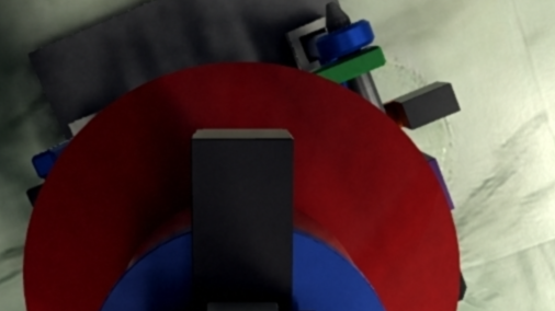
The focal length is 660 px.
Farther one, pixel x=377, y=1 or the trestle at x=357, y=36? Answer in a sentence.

Of pixel x=377, y=1 and the trestle at x=357, y=36, the one with the larger depth is pixel x=377, y=1.

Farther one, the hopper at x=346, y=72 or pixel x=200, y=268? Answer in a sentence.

Of the hopper at x=346, y=72 and pixel x=200, y=268, the one with the larger depth is the hopper at x=346, y=72.

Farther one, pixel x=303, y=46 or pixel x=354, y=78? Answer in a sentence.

Of pixel x=303, y=46 and pixel x=354, y=78, the one with the larger depth is pixel x=303, y=46.

